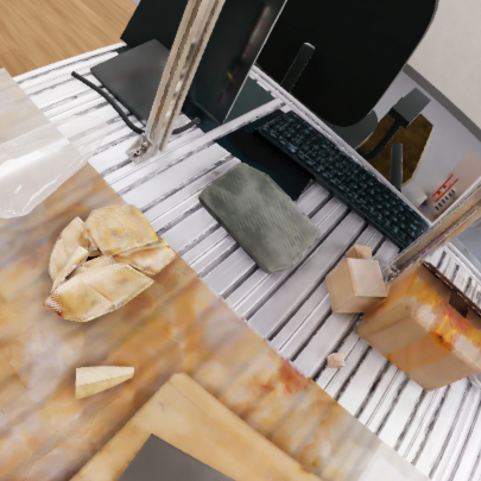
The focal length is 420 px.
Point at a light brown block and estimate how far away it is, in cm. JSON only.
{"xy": [352, 274], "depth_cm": 54.1}
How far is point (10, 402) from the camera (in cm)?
35.5
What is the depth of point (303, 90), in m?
1.176
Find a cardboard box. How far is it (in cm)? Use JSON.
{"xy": [431, 331], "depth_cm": 46.9}
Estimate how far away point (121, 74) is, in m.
0.679
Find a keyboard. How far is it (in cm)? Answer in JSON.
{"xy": [397, 228], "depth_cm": 69.1}
